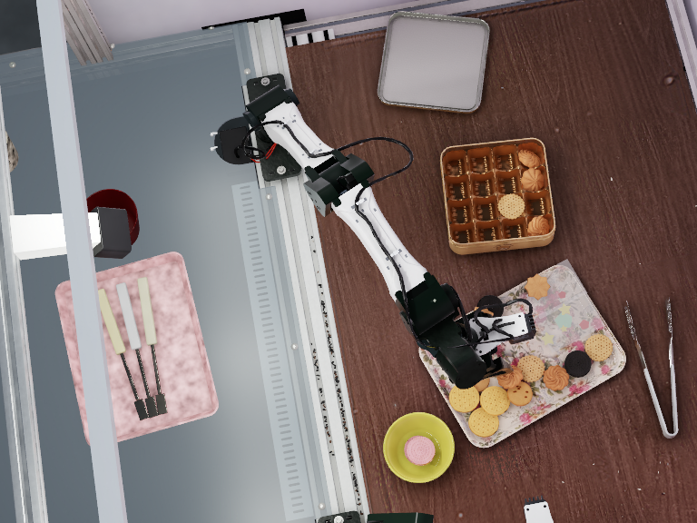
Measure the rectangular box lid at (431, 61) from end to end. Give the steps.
Physical span: about 18.9 cm
Endpoints: (382, 56), (485, 67)
Apparent span = sqrt((485 - 382)^2 + (67 - 56)^2) = 104 px
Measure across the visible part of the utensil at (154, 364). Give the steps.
Physical span: about 24.3 cm
Endpoints: (142, 277), (162, 413)
Apparent span = sqrt((162 - 142)^2 + (413 - 277)^2) = 137 px
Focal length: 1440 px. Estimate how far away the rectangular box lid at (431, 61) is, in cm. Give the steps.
Depth = focal length * physical span / apparent span = 1440 * 18.9 / 104 = 261.7 cm
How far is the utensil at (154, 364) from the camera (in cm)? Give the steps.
Depth = focal length * physical span / apparent span = 1440 * 24.3 / 137 = 255.4 cm
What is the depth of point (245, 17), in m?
2.663
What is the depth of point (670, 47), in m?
2.627
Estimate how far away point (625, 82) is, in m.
2.609
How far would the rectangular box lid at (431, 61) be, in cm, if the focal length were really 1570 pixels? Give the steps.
Depth = focal length * physical span / apparent span = 1570 * 18.9 / 104 = 285.3 cm
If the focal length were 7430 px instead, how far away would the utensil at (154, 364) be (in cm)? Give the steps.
Depth = focal length * physical span / apparent span = 7430 * 24.3 / 137 = 1317.9 cm
